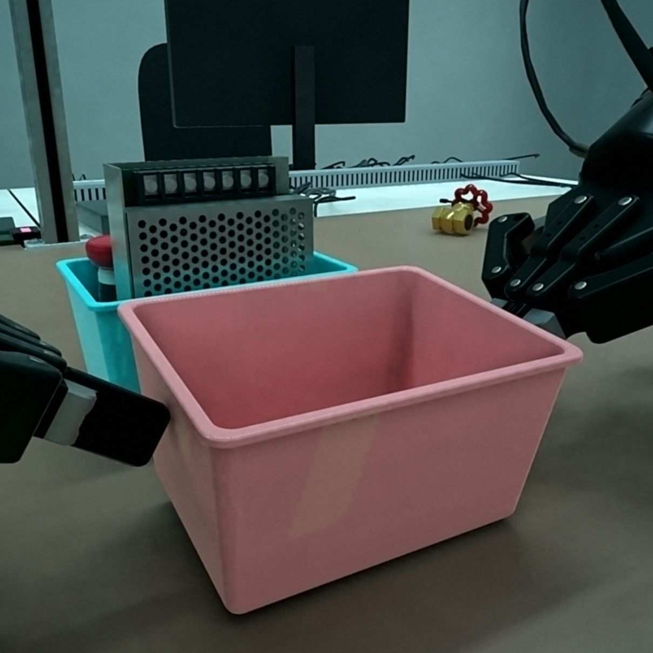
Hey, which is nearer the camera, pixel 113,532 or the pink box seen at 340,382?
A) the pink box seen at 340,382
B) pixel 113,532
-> B) pixel 113,532
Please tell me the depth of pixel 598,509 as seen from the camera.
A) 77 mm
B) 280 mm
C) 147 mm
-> B) 280 mm
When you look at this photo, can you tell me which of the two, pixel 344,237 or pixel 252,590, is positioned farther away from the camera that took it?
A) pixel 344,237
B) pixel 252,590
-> A) pixel 344,237
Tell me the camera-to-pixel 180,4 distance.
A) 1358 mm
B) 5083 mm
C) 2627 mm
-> A) 1358 mm
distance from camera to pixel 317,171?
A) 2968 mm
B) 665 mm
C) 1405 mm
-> C) 1405 mm
